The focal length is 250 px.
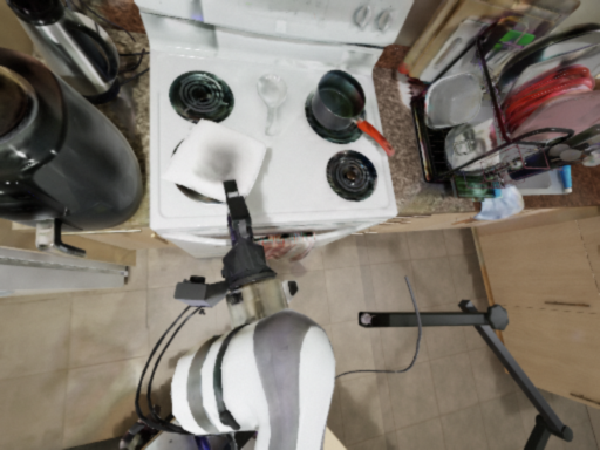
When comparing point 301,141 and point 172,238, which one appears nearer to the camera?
point 172,238

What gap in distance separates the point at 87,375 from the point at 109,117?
130.0cm

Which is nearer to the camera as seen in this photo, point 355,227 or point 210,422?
point 210,422

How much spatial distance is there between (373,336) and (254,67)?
5.475 feet

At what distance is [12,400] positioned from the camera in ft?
3.847

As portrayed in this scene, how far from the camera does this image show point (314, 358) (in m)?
0.220

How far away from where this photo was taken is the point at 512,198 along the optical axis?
1.079 metres

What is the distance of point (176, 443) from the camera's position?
68.2cm

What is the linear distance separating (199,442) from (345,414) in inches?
46.28

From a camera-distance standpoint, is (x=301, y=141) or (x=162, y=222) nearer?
(x=162, y=222)

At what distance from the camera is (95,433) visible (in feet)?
4.017

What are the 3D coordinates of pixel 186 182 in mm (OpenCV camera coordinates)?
(-191, -72, 424)

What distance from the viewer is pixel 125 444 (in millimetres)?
721

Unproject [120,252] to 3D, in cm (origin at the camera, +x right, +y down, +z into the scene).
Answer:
(-87.5, 13.4, 122.1)

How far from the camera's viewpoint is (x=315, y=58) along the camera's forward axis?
0.881 meters

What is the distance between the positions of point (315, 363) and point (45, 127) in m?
0.531

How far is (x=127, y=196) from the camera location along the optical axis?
23.69 inches
